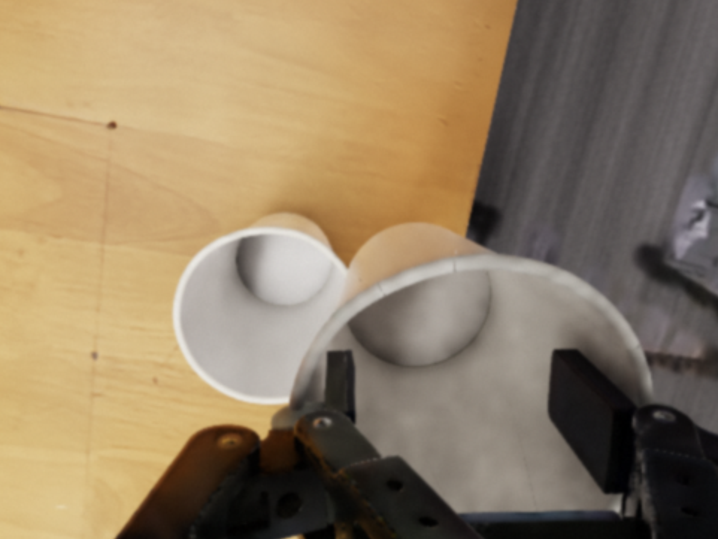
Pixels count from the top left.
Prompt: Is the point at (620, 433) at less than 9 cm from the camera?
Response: No

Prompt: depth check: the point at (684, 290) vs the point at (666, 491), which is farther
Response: The point at (684, 290) is the more distant one.

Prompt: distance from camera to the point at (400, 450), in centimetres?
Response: The point at (400, 450) sits about 19.6 cm away.

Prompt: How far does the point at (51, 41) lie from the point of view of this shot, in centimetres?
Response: It's about 33.6 cm away.

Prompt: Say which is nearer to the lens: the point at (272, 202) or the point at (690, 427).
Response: The point at (690, 427) is in front.

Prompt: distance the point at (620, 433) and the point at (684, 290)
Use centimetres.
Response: 140.0 cm or so.

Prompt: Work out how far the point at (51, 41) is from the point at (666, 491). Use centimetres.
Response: Somewhere around 37.3 cm.

